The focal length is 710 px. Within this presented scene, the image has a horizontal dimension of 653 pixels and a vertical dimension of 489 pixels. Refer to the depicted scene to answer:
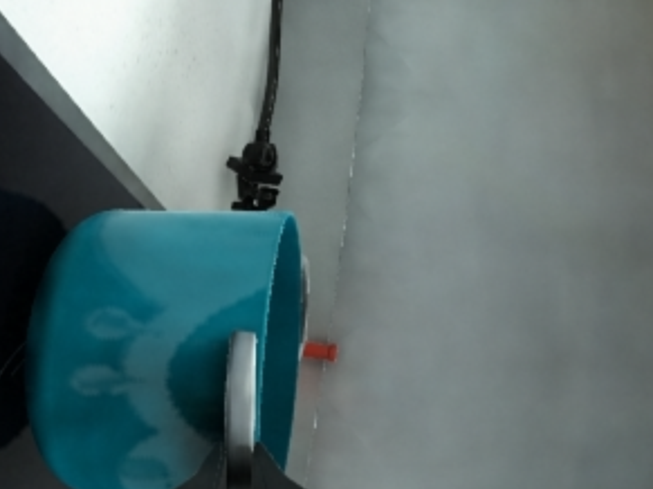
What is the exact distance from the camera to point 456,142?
27.13 inches

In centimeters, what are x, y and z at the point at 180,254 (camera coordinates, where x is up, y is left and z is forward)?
(-0.3, 4.5, 21.8)

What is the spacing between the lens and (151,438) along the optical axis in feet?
0.67

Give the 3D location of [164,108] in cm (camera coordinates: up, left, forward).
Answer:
(7.5, 8.9, 38.1)

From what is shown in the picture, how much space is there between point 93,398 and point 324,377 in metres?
0.45

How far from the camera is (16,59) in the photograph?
0.20m

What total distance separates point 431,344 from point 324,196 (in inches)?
6.71

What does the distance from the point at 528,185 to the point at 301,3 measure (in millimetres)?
298

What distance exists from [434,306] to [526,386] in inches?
4.57

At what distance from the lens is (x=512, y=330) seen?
0.65m

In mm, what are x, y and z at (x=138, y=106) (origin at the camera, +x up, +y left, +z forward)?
(67, 93, 335)

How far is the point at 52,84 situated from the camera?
228mm

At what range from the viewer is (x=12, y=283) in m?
0.22

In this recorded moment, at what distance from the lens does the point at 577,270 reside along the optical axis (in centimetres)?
65.9

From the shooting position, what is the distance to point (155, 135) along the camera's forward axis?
37.2 cm

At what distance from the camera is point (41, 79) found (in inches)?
8.60
